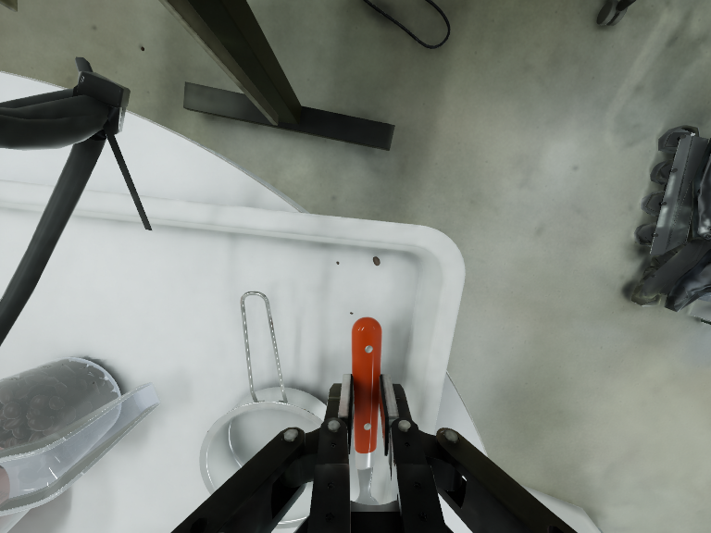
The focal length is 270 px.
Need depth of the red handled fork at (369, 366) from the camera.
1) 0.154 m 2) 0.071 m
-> 1)
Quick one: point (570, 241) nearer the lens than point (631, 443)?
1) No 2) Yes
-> 2)
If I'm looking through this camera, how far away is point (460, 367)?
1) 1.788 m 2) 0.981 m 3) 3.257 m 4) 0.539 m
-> 2)
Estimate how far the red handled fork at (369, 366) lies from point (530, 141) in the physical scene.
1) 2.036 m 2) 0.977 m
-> 2)
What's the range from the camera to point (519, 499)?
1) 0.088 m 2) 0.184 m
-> 1)
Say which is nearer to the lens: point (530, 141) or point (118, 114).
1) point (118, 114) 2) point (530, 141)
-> 1)
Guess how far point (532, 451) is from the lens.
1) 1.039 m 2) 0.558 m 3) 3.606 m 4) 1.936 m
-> 1)
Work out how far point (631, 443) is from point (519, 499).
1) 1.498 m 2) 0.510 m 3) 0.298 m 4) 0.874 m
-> 1)
